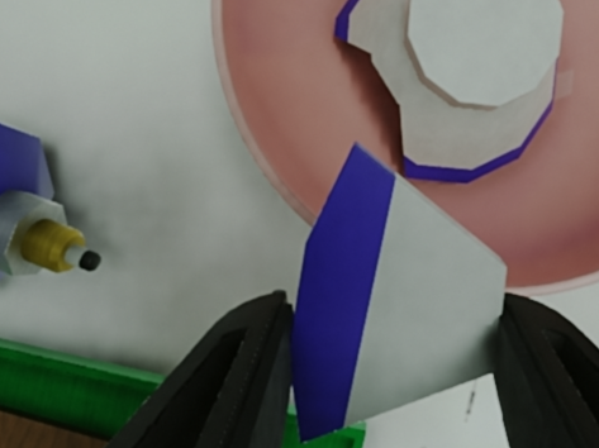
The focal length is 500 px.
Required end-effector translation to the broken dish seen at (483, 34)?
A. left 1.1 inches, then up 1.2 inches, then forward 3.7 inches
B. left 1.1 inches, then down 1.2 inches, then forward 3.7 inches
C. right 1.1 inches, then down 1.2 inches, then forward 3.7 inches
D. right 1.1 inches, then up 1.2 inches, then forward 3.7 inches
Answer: D. right 1.1 inches, then up 1.2 inches, then forward 3.7 inches
